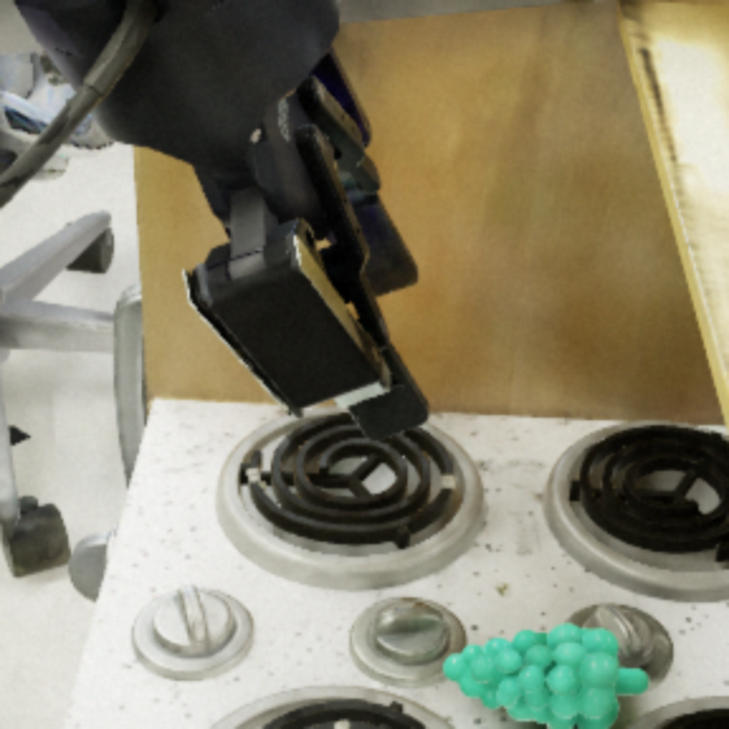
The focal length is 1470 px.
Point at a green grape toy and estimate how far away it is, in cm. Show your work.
Position in the image: (537, 677)
Endpoints: (446, 675), (648, 675)
Size in the image = 648 - 446 = 202 px
Real size: about 8.6 cm
Depth = focal length * real size / size in the image = 1470 * 8.6 / 202 = 62.6 cm
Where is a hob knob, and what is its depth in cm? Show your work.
Position in the image: (203, 629)
Endpoints: (167, 647), (217, 597)
Size in the image = sqrt((217 - 167)^2 + (647 - 597)^2) = 71 px
Real size: about 3.3 cm
Depth = focal length * real size / size in the image = 1470 * 3.3 / 71 = 68.3 cm
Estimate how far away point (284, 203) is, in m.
0.390
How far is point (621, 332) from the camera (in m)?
0.790
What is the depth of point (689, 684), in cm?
66.1
